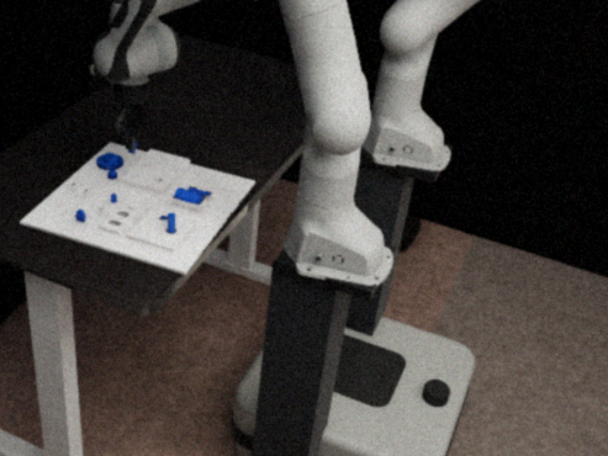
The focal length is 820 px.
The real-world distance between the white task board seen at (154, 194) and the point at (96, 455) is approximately 0.80m.
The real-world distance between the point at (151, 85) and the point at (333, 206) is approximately 0.92m.
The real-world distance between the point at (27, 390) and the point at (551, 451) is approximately 1.50m.
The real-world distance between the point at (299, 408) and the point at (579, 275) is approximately 1.60m.
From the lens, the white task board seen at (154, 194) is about 1.82m away.
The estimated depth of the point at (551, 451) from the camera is 2.37m.
